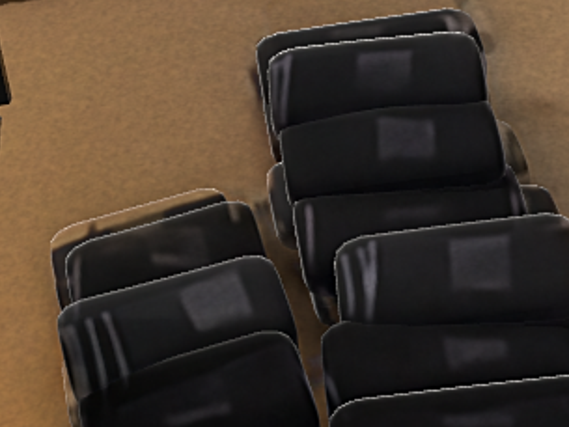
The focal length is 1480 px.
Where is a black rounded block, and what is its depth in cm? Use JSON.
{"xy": [105, 353], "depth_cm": 44.7}
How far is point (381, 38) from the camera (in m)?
0.56
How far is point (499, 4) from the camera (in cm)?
61.8
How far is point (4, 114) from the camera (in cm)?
59.1
